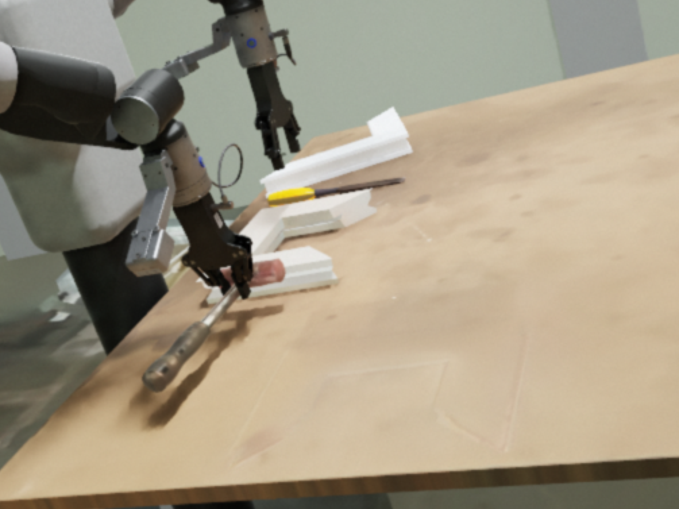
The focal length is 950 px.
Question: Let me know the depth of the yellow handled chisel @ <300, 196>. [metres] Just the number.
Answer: 1.60

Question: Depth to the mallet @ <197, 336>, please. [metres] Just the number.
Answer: 1.07

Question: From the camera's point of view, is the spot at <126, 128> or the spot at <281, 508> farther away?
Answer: spot at <281, 508>

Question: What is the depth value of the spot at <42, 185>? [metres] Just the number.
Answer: 1.31

